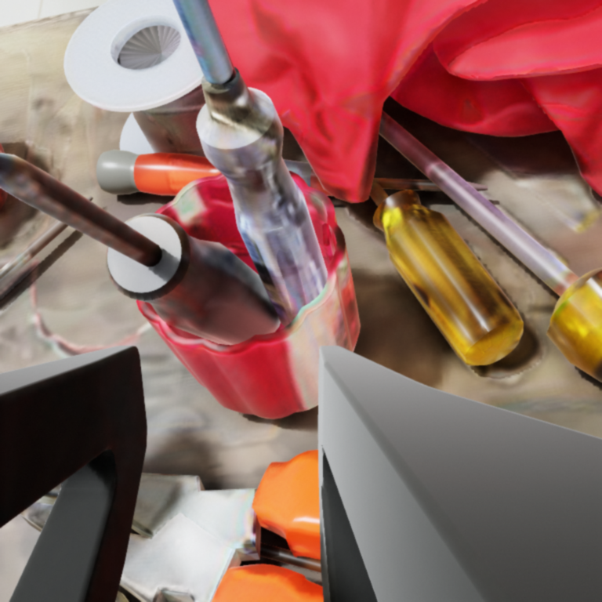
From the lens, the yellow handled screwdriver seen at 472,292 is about 17.5 cm away.
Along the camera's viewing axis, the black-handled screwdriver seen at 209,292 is 13.8 cm out.
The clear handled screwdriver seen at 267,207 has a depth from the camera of 13.9 cm.
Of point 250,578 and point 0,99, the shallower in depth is point 250,578.
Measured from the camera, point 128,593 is 17.6 cm away.
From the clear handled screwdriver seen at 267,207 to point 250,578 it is 8.2 cm.
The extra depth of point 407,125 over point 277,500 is 6.8 cm.
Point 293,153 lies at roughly 23.3 cm from the camera.
